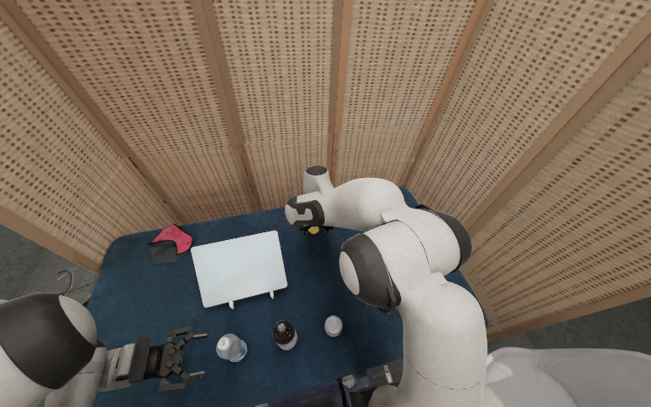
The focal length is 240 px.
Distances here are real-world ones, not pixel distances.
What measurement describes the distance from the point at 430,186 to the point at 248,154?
102.9 centimetres

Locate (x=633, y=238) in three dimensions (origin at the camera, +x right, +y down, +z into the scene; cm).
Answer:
(92.4, 10.5, 70.5)

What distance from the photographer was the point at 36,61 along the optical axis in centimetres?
74.5

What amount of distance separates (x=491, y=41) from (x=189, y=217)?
1761 mm

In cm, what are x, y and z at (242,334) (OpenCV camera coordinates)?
(-28.4, 44.5, 80.0)

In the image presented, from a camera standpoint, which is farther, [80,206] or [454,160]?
[454,160]

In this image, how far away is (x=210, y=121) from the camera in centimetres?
108.9

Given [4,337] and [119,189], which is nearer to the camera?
[4,337]

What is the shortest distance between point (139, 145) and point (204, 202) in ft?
1.546

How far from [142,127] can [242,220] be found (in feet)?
1.912

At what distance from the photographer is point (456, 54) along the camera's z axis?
967 millimetres

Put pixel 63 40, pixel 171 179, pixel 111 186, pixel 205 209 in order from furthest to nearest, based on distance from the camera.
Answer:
pixel 205 209
pixel 171 179
pixel 111 186
pixel 63 40

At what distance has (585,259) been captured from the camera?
2.719ft

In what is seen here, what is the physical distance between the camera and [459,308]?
0.959ft

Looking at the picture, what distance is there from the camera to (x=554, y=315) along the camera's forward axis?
1017 mm

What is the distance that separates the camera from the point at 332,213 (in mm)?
507

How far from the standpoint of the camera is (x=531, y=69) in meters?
0.747
